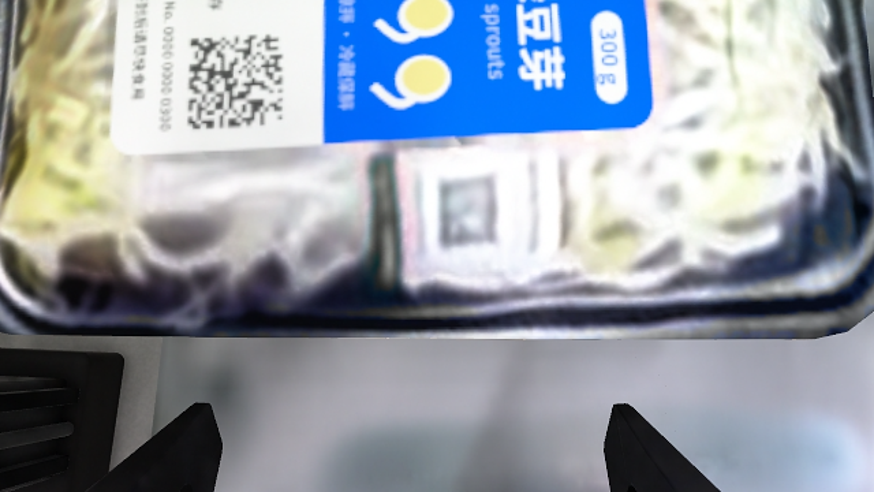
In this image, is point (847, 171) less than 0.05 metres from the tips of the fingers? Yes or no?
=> no
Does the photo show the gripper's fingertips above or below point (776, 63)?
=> below
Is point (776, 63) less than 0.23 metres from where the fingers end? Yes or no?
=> yes
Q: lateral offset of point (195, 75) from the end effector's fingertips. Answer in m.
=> left 0.040 metres
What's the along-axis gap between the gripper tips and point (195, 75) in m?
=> roughly 0.028 metres
